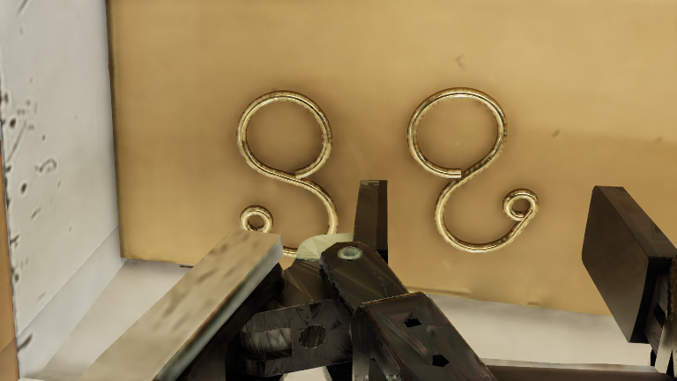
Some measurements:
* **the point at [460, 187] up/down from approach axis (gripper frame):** down 2.6cm
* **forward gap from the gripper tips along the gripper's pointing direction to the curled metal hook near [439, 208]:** 7.5cm
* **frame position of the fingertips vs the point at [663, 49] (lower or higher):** lower
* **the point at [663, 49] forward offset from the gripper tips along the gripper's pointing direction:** 7.2cm
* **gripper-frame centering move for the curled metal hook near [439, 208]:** left 0.3cm; down 3.4cm
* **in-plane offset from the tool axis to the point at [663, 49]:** right 6.8cm; up 2.9cm
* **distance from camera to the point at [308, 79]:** 23.5cm
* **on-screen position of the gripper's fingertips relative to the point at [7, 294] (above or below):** above
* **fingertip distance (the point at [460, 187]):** 8.2cm
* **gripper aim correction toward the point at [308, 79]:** left 5.3cm; up 1.6cm
